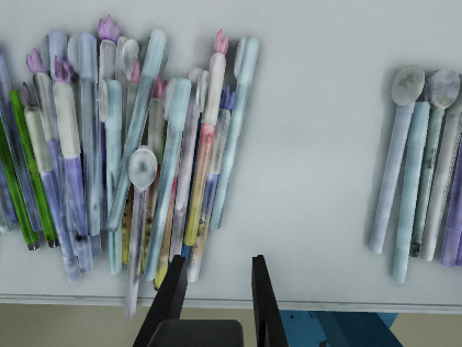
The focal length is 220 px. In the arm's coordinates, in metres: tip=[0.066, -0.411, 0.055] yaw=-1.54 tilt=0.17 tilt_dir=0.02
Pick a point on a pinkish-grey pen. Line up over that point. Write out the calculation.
Pinkish-grey pen: pixel (148, 171)
Going straight down, the gripper lands at: (222, 234)
Error right in the picture ≈ -0.051 m
Error up in the picture ≈ 0.060 m
Picture right, in the arm's axes = (cos(yaw), sin(yaw)) = (cos(-1.54), sin(-1.54)) = (0.031, -1.000)
Picture up, in the arm's axes = (-sin(yaw), cos(yaw)) = (1.000, 0.031)
Move = error right × picture right + error up × picture up = -0.051 × (0.031, -1.000) + 0.060 × (1.000, 0.031) = (0.058, 0.053) m
New position = tip + move = (0.066, -0.411) + (0.058, 0.053) = (0.124, -0.358) m
Length of the move = √(0.058² + 0.053²) = 0.079 m
Lined up before moving (within 0.02 m)? 0.079 ≥ 0.02, so no
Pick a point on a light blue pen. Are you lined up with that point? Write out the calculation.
Light blue pen: pixel (158, 56)
Going straight down, the gripper lands at: (222, 234)
Error right in the picture ≈ -0.044 m
Error up in the picture ≈ 0.142 m
Picture right, in the arm's axes = (cos(yaw), sin(yaw)) = (cos(-1.54), sin(-1.54)) = (0.031, -1.000)
Picture up, in the arm's axes = (-sin(yaw), cos(yaw)) = (1.000, 0.031)
Move = error right × picture right + error up × picture up = -0.044 × (0.031, -1.000) + 0.142 × (1.000, 0.031) = (0.141, 0.048) m
New position = tip + move = (0.066, -0.411) + (0.141, 0.048) = (0.207, -0.363) m
Length of the move = √(0.141² + 0.048²) = 0.149 m
Lined up (within 0.02 m)? 0.149 ≥ 0.02, so no
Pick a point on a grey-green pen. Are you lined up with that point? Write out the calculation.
Grey-green pen: pixel (447, 85)
Going straight down, the gripper lands at: (222, 234)
Error right in the picture ≈ 0.165 m
Error up in the picture ≈ 0.121 m
Picture right, in the arm's axes = (cos(yaw), sin(yaw)) = (cos(-1.54), sin(-1.54)) = (0.031, -1.000)
Picture up, in the arm's axes = (-sin(yaw), cos(yaw)) = (1.000, 0.031)
Move = error right × picture right + error up × picture up = 0.165 × (0.031, -1.000) + 0.121 × (1.000, 0.031) = (0.126, -0.161) m
New position = tip + move = (0.066, -0.411) + (0.126, -0.161) = (0.192, -0.572) m
Length of the move = √(0.126² + (-0.161)²) = 0.204 m
Lined up (within 0.02 m)? 0.204 ≥ 0.02, so no
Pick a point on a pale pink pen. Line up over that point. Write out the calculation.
Pale pink pen: pixel (187, 153)
Going straight down, the gripper lands at: (222, 234)
Error right in the picture ≈ -0.024 m
Error up in the picture ≈ 0.073 m
Picture right, in the arm's axes = (cos(yaw), sin(yaw)) = (cos(-1.54), sin(-1.54)) = (0.031, -1.000)
Picture up, in the arm's axes = (-sin(yaw), cos(yaw)) = (1.000, 0.031)
Move = error right × picture right + error up × picture up = -0.024 × (0.031, -1.000) + 0.073 × (1.000, 0.031) = (0.072, 0.026) m
New position = tip + move = (0.066, -0.411) + (0.072, 0.026) = (0.138, -0.385) m
Length of the move = √(0.072² + 0.026²) = 0.077 m
Lined up before moving (within 0.02 m)? 0.077 ≥ 0.02, so no
